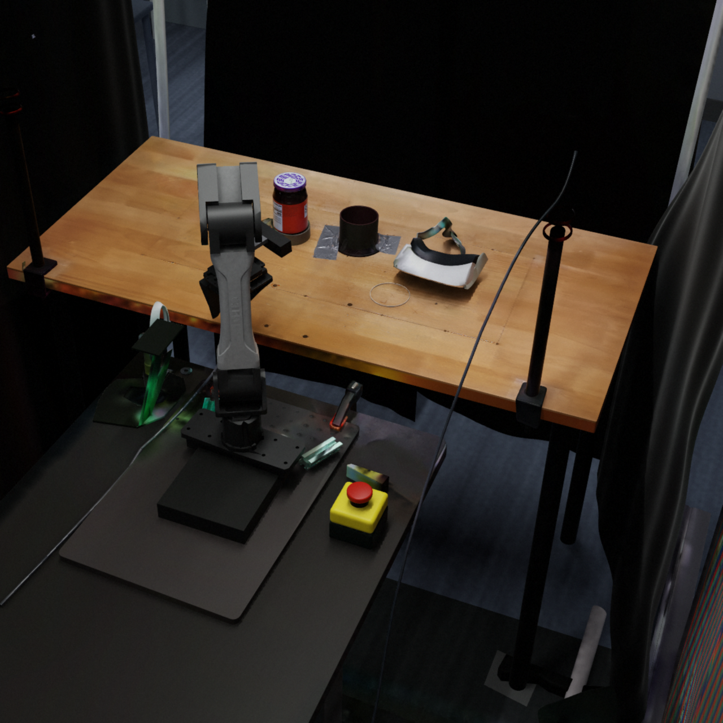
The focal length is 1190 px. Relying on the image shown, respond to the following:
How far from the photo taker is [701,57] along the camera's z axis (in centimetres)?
247.4

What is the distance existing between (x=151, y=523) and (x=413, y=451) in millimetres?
458

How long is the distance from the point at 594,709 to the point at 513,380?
2.660 feet

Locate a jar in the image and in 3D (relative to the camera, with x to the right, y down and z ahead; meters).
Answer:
(288, 217), at (-0.149, -0.294, 2.433)

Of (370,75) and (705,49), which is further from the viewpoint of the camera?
(370,75)

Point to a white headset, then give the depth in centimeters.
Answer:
(411, 254), 235.8 centimeters

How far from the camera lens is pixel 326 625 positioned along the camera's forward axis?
1734 mm

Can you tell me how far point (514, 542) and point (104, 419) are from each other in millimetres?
1302

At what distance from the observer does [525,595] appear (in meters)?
2.47

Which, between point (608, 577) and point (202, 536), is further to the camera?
point (608, 577)

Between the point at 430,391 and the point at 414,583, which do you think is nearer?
the point at 414,583

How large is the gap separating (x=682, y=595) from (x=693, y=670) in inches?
30.92

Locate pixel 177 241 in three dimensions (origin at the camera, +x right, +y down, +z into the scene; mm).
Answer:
(-382, -248, 2473)

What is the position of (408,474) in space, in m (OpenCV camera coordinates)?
(0.077, 0.188, 1.981)

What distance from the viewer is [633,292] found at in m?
2.37

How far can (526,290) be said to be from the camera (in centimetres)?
236.9

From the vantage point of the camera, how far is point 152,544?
1.83 m

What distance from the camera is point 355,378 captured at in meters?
3.39

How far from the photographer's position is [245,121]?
2.99m
